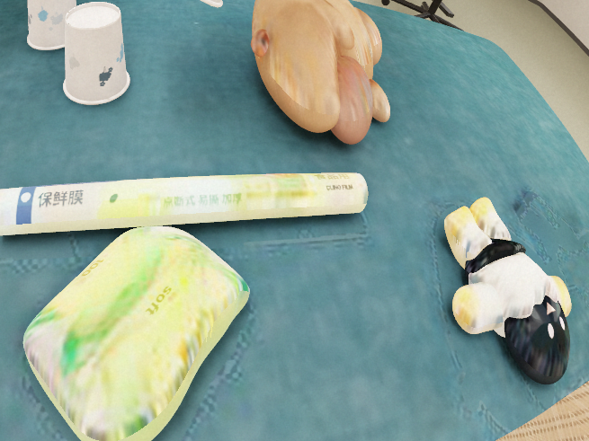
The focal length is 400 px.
what's the gap in depth from the yellow-green rounded block @ (175, 313) to the spot at (420, 241)
Answer in cm.
Answer:
16.4 centimeters.
What's the depth of the tan plush toy @ (302, 21) in this frame? Answer in cm.
Answer:
36.5 centimeters.
the depth at the spot at (379, 315)? Answer in cm.
Answer:
32.2 centimeters.
Compute the depth of the spot at (452, 347) in camera coordinates. Answer in cm.
Answer:
32.6 centimeters.
Is the spot at (201, 389) further away from the camera than the spot at (156, 138)?
Answer:
No.
